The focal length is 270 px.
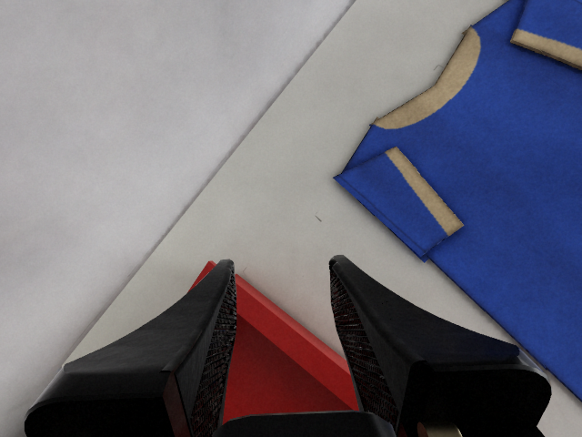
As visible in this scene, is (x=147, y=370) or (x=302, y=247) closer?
(x=147, y=370)

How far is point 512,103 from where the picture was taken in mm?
296

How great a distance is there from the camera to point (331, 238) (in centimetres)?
31.8

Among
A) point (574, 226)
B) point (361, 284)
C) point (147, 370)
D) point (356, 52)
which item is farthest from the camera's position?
point (356, 52)

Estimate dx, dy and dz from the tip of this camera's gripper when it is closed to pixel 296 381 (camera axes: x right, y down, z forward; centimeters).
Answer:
(0.8, 15.8, 18.4)

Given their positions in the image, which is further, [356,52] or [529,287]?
[356,52]

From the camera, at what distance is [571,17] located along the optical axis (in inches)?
11.44

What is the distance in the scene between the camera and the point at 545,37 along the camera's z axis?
29.3 cm

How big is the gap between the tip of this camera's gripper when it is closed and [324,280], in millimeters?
203

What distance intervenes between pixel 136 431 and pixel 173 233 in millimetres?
334

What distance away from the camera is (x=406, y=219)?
11.73 inches

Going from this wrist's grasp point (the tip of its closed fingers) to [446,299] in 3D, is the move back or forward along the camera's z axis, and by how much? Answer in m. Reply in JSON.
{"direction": "forward", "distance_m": 0.172}

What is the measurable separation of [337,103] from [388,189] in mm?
123

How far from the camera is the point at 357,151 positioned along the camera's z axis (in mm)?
317

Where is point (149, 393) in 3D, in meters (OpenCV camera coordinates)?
(-0.023, 0.028, 0.043)

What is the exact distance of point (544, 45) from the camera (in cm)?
29.2

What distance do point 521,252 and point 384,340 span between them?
0.30 metres

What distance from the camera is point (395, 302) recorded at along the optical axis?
0.08 metres

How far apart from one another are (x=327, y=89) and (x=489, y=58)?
0.17m

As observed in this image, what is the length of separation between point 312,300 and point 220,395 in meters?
0.24

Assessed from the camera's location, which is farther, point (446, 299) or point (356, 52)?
point (356, 52)

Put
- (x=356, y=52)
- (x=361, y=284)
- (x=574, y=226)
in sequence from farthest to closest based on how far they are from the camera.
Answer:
(x=356, y=52) > (x=574, y=226) > (x=361, y=284)

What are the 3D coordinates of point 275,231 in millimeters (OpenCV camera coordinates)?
(-20, 16, 330)

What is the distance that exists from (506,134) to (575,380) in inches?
9.55

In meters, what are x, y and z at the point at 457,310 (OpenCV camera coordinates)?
(0.173, 0.096, 0.291)

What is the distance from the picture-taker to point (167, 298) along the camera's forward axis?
0.34m

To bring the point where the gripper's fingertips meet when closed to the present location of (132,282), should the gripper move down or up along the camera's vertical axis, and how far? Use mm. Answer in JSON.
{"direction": "down", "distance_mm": 60}
